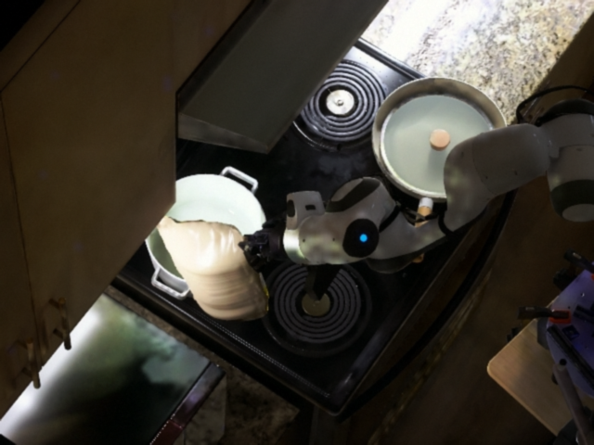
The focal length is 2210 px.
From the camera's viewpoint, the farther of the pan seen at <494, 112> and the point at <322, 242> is the pan seen at <494, 112>.
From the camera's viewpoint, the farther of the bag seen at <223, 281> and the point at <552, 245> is the point at <552, 245>.
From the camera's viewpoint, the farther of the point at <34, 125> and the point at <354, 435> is the point at <354, 435>.
